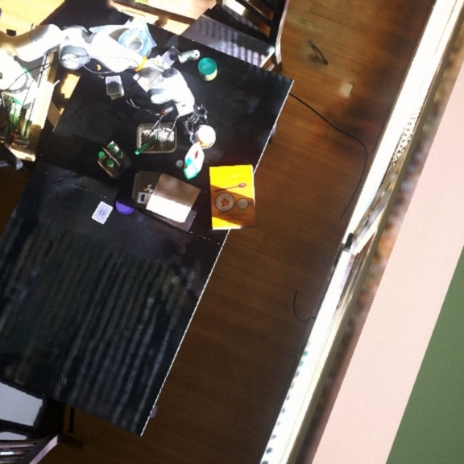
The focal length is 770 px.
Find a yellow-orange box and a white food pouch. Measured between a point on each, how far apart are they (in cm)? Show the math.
Yellow-orange box: pixel (234, 208), depth ≈ 349.5 cm
White food pouch: pixel (192, 165), depth ≈ 347.3 cm
Gap across the image ≈ 26.7 cm
Depth gap = 349.5 − 347.3 = 2.2 cm
Total distance = √(gap across the image² + depth gap²) = √(26.7² + 2.2²) = 26.8 cm
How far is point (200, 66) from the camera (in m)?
3.614
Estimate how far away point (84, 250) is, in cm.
349.3
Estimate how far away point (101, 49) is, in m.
3.128
